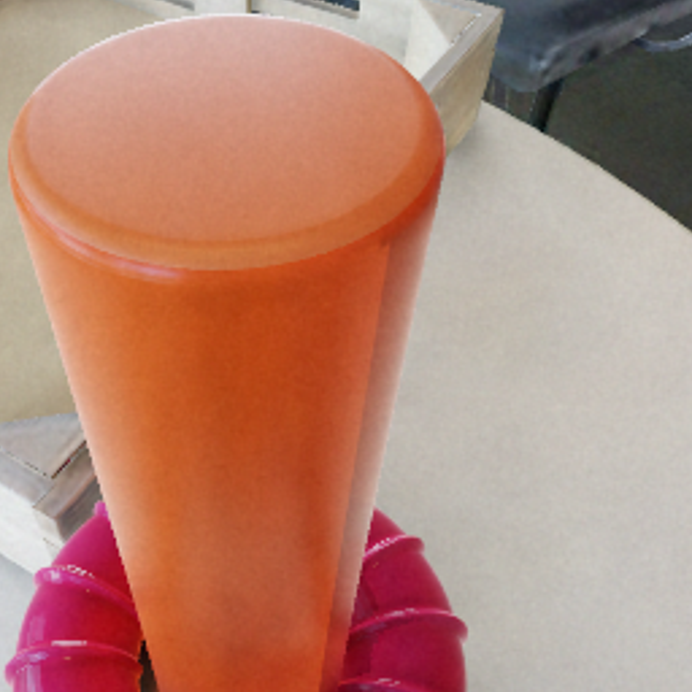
Is the ring holder located at 177,279 more than 1.7 inches from where the picture was taken?
Yes
Find the depth of point 414,517. Give it in inches. Roughly is fine. Just the number.
11
What depth does the camera see point 247,182 at, in inches? Roughly is fine. Just the number.
3
How far away does point 360,652 sit from the point where this was shot, in inches? Roughly is fine. Just the number.
6
